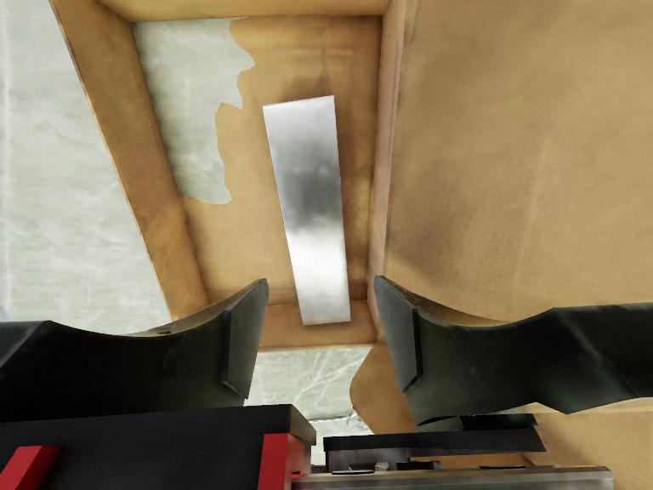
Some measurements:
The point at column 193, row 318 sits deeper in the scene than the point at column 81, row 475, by 5.8 cm.
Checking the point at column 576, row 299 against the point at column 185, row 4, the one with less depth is the point at column 576, row 299.
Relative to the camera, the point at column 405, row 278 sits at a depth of 16.4 cm.
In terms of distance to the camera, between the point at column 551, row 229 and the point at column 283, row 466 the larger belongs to the point at column 551, row 229.
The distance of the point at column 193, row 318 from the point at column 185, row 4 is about 19.5 cm.
